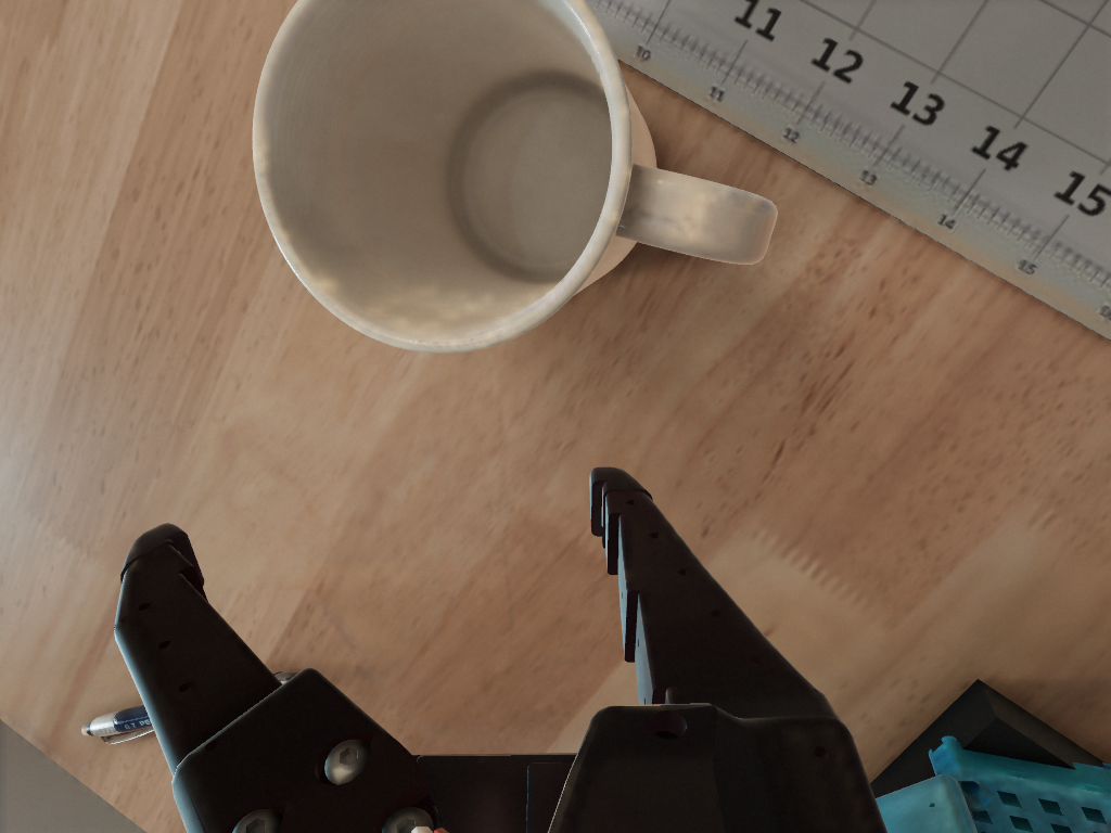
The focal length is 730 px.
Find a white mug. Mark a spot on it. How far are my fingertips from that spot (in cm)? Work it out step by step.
Where the fingertips would meet: pixel (527, 480), depth: about 14.9 cm
White mug: pixel (512, 210), depth: about 23.6 cm
Forward = object depth - fingertip depth = 23.6 - 14.9 = 8.7 cm
Right of the fingertips: about -0.8 cm
Down from the fingertips: about -8.0 cm
Total distance = sqrt(forward^2 + right^2 + down^2) = sqrt(8.7^2 + (-0.8)^2 + (-8.0)^2) = 11.8 cm
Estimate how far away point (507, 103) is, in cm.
22.8
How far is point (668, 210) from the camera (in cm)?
14.5
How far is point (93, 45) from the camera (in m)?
0.27
